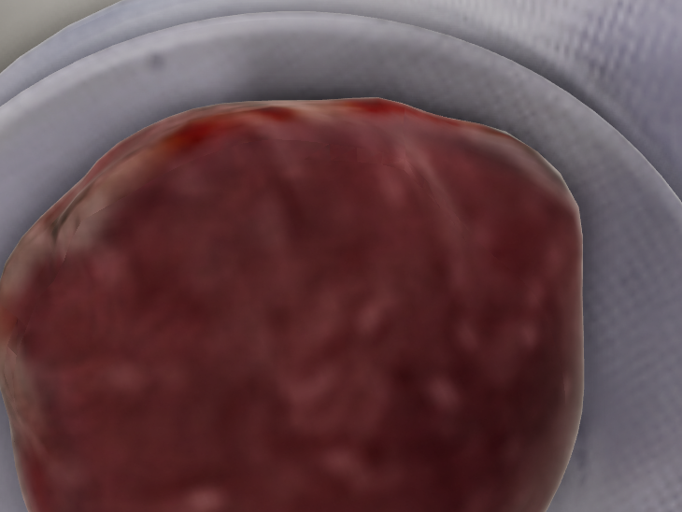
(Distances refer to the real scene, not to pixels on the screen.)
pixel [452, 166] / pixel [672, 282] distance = 0.047 metres.
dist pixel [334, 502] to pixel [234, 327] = 0.021 metres.
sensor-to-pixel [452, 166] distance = 0.114 metres.
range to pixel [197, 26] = 0.129 metres.
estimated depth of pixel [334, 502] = 0.100 metres.
